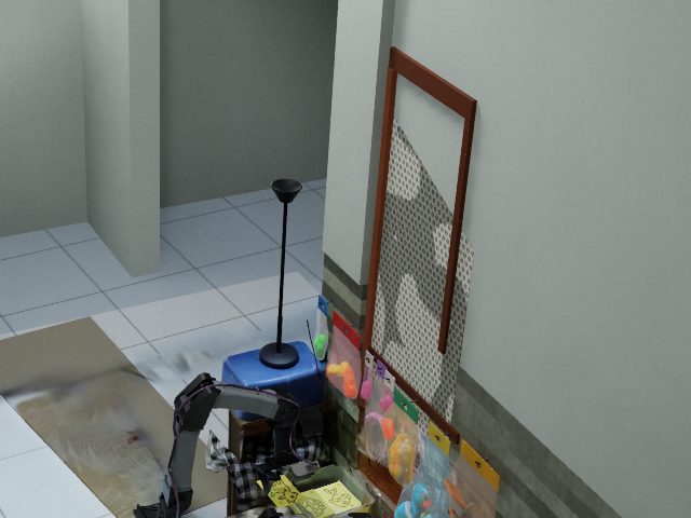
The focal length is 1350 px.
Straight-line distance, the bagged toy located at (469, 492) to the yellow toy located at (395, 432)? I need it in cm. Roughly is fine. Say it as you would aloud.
thirty centimetres
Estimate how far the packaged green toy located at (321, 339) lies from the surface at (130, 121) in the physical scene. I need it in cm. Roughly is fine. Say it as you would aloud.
one hundred fifty-nine centimetres
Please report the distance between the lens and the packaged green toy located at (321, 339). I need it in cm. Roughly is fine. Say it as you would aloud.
three hundred sixty-six centimetres
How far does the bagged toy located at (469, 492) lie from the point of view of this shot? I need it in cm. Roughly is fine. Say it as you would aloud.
three hundred sixteen centimetres
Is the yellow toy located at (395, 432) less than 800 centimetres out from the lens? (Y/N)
Y
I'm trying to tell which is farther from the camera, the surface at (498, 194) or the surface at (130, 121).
the surface at (130, 121)
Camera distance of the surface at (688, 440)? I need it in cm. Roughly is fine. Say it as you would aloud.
two hundred fifty-one centimetres
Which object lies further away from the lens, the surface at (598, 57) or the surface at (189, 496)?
the surface at (189, 496)
